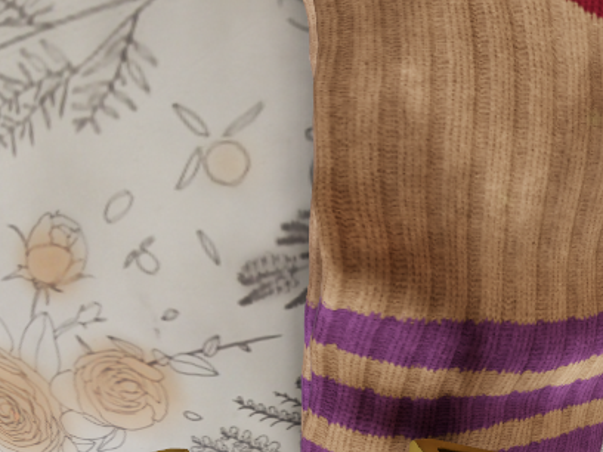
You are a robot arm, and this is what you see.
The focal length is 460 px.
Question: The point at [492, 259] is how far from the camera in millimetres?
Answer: Roughly 87 mm.

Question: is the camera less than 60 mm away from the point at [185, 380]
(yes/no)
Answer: No

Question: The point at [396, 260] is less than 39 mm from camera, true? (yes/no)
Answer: No

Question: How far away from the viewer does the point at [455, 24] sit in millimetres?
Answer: It's roughly 76 mm from the lens.

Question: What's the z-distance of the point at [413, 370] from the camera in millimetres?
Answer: 90 mm from the camera.

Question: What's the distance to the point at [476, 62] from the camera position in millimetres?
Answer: Looks like 78 mm.

